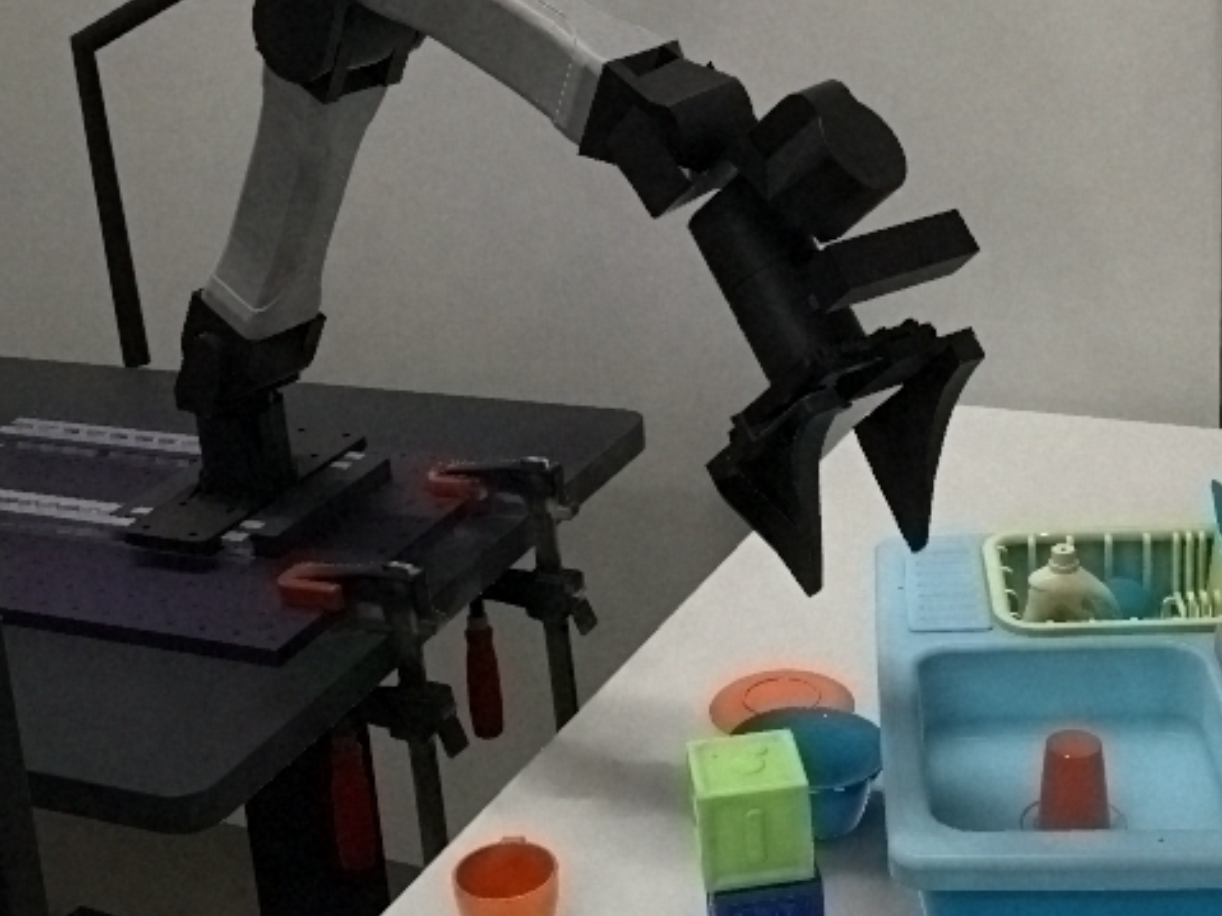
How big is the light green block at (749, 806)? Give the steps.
True size ≈ 7.3 cm
Edges: (740, 734), (760, 884)
Size in pixels = √((760 − 740)² + (884 − 734)²) = 151 px
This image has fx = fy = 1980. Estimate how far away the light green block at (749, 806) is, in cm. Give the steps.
Depth = focal length × true size / size in pixels = 1980 × 7.3 / 151 = 95.7 cm
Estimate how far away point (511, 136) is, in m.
1.949
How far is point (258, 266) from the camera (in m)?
1.277
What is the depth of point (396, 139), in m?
2.010
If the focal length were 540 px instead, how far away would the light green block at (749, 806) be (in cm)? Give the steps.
Depth = focal length × true size / size in pixels = 540 × 7.3 / 151 = 26.1 cm
